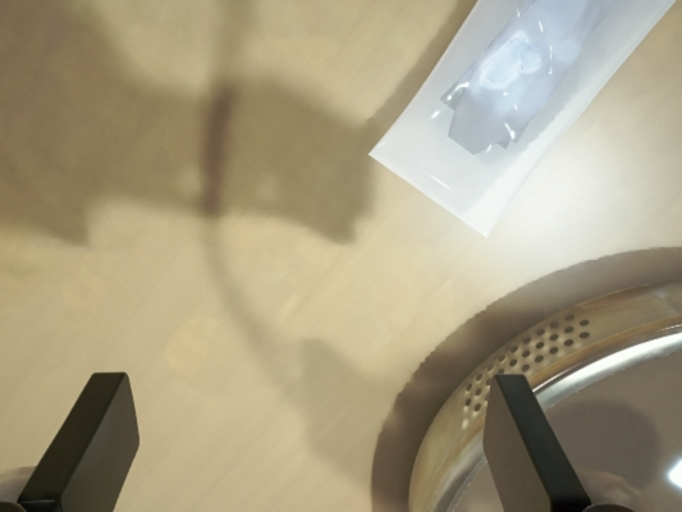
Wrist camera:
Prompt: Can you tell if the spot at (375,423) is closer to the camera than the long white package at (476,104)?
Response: no

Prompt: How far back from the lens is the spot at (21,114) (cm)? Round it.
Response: 18 cm

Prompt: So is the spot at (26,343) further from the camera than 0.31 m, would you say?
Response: no

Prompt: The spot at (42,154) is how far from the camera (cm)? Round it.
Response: 18 cm

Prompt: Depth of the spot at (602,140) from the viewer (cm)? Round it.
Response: 19 cm

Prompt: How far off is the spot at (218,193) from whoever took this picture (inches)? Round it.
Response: 7 in

